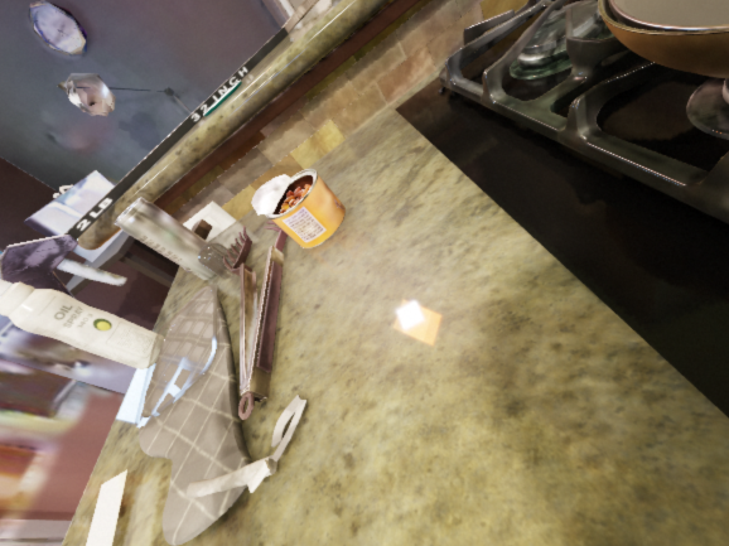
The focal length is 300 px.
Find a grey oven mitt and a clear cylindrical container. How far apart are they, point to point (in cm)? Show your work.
Grey oven mitt: pixel (193, 434), depth: about 28.8 cm
Clear cylindrical container: pixel (168, 231), depth: about 44.7 cm
Difference across the image: about 24.8 cm
Depth difference = 44.7 - 28.8 = 15.9 cm
Distance = sqrt(difference across the image^2 + depth difference^2) = sqrt(24.8^2 + 15.9^2) = 29.5 cm
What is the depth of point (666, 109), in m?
0.23
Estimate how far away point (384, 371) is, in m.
0.23
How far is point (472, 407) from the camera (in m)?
0.18
